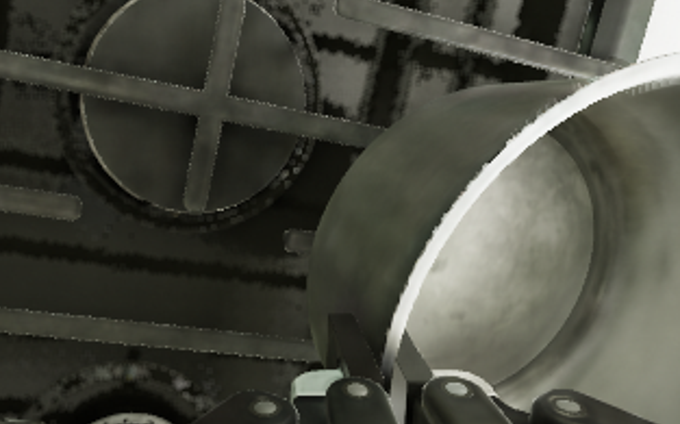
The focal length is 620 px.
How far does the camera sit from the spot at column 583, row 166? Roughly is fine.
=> Roughly 25 cm.
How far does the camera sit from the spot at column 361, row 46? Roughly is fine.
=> Roughly 33 cm.
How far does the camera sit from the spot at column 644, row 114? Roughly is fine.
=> Roughly 21 cm.
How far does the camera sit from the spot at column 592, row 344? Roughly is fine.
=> Roughly 26 cm.
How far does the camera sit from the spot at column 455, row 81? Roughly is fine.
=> Roughly 34 cm.
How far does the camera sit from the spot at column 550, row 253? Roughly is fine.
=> Roughly 25 cm.
